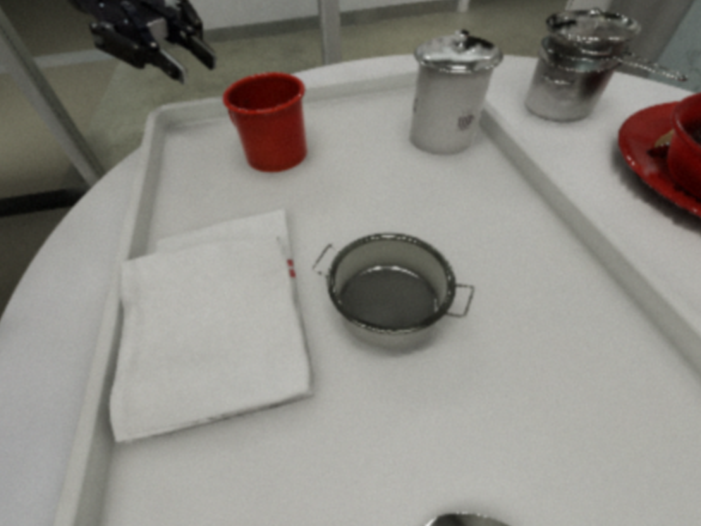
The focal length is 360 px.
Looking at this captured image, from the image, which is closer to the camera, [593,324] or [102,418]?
[102,418]

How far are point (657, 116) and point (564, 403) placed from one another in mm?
418

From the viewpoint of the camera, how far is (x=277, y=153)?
42.6 cm

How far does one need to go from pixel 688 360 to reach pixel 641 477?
10.1cm

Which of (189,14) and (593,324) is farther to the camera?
(189,14)

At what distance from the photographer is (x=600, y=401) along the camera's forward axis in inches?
10.22

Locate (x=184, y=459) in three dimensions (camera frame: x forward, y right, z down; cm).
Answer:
(23.6, -11.5, 13.5)

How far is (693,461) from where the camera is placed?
0.770 ft

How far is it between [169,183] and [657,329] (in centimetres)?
51.0

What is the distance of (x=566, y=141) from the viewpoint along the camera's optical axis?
48.2 cm

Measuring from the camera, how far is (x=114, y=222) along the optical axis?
403 mm

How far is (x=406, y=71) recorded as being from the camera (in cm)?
56.2

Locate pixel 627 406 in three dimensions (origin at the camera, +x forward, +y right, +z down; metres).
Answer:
(0.257, 0.191, 0.101)

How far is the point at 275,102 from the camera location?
46.1 cm

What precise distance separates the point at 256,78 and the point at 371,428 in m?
0.40

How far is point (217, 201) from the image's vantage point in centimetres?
41.5

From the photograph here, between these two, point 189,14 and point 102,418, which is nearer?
point 102,418
